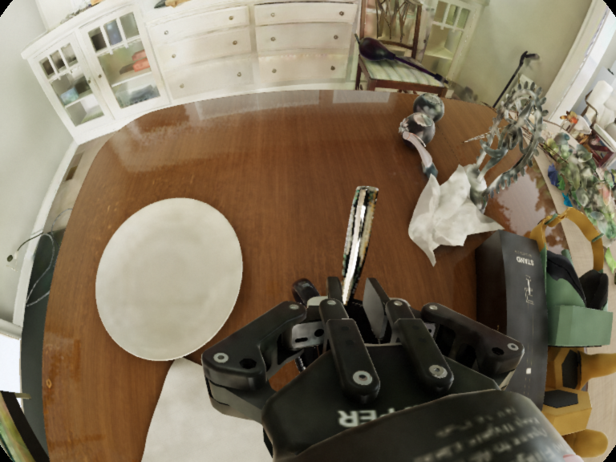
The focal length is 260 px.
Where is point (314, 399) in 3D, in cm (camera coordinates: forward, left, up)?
(6.5, -0.2, -5.0)

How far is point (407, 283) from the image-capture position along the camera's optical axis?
1.027ft

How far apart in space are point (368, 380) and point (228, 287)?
24.2cm

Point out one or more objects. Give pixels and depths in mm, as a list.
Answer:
- pale pink curved rod (423, 154): 389 mm
- ornament (477, 180): 364 mm
- crumpled white tissue (436, 221): 332 mm
- white plate (176, 281): 289 mm
- dark purple long-necked bulb (373, 46): 1229 mm
- silver cutlery (365, 211): 158 mm

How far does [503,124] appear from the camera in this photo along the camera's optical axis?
51.8 centimetres

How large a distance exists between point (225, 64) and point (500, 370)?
2.020m

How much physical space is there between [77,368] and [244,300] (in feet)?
0.953

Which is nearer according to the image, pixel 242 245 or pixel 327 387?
pixel 327 387

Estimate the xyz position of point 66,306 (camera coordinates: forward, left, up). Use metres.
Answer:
(0.271, 0.386, -0.121)

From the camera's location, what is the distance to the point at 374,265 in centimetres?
32.4

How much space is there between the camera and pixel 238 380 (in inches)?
2.83

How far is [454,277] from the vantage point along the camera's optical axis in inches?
12.45

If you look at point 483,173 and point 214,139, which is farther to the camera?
point 214,139

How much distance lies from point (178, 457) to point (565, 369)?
0.544 meters

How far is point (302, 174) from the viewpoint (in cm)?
39.5

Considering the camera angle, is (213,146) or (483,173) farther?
(213,146)

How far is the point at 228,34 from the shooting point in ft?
4.286

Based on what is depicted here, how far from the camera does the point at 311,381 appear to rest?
2.87 inches
